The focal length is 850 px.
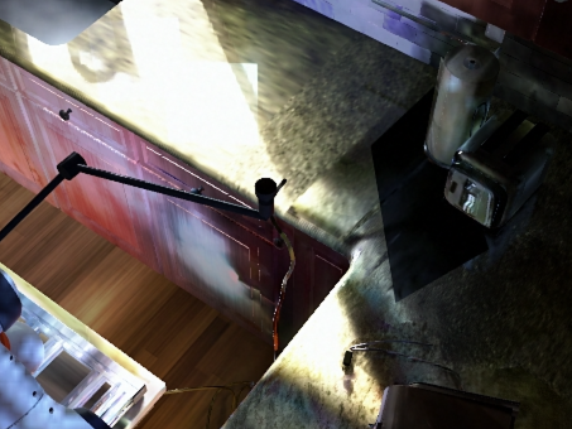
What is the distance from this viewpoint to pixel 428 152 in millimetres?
2034

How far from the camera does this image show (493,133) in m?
1.85

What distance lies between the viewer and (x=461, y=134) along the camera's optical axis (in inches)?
75.51

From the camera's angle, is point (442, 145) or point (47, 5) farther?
point (47, 5)

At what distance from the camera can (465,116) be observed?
1.87 metres

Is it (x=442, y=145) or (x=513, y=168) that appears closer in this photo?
(x=513, y=168)

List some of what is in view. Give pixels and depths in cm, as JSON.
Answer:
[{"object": "toaster", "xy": [482, 162], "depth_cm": 180.0}, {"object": "paper towel roll", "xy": [450, 111], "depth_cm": 187.7}]

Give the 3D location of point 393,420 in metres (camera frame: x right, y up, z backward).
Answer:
(0.162, -0.311, -1.278)

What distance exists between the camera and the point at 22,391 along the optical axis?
41.01 inches

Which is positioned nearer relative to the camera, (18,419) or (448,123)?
(18,419)

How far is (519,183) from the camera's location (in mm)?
1783

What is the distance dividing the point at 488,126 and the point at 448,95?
11.3 centimetres

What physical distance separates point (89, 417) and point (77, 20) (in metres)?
1.81

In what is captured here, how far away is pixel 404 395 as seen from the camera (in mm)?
1299

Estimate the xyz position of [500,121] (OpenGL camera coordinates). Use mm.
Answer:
(475, 205, -1868)

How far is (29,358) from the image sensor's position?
55.50 inches

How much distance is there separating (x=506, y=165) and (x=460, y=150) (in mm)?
105

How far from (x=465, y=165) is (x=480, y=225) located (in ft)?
0.57
